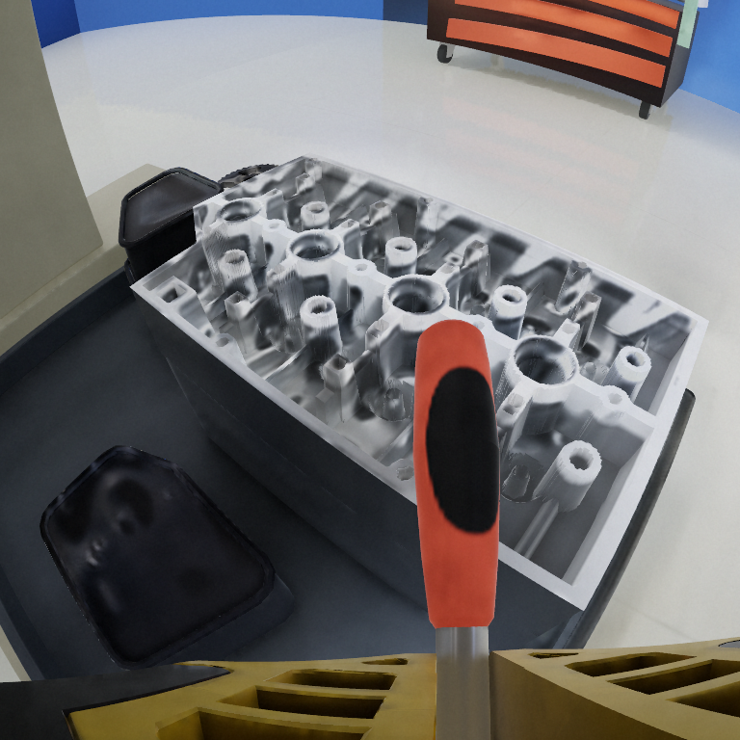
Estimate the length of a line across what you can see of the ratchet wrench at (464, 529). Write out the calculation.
True size ≈ 1.2 cm
Endpoints: (419, 529), (498, 529)
Apparent size = 498 - 419 = 79 px
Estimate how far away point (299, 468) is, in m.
0.29
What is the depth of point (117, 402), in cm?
46.1
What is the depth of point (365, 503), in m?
0.25
